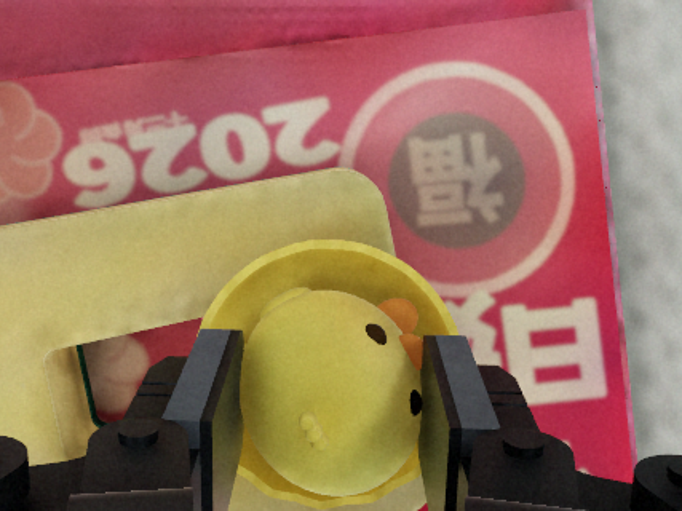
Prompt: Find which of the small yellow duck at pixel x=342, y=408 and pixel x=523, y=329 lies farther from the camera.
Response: Pixel x=523, y=329.

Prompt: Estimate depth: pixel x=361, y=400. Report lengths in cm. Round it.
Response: 15 centimeters.

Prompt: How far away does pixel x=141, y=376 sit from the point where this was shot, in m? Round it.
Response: 0.21 meters.

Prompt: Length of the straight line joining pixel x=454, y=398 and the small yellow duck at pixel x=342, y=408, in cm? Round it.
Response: 2 centimeters.

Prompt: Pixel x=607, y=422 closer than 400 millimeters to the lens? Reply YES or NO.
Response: YES.

